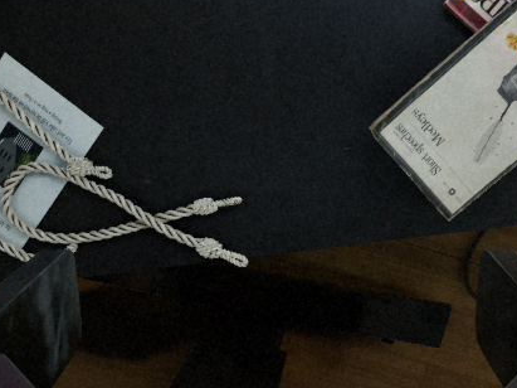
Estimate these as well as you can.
**Question:** As seen by the hand camera, should the hand move up or down to line up on the spot at (478, 33)?
**Answer:** up

**Question:** What's the horizontal offset of the cream book at (449, 148) from the tool tip in this view (cm)? Leave out the unit. Positive means right.
**Answer:** 13.8

**Question:** I want to point straight at the spot at (492, 37). In my camera view, up or down?
**Answer:** up

**Question:** sideways offset the spot at (492, 37) vs gripper
Measure in cm. Leave out the unit. Count right as positive.
**Answer:** 16.7

**Question:** What left-right shift would put the TCP in line with the spot at (478, 33) (cm)? Leave out the unit. Count right as positive.
**Answer:** 15.5

**Question:** Estimate how much forward motion is left before the fingertips draw even with the spot at (478, 33). Measure in cm. Leave out the unit.
**Answer:** 38.7

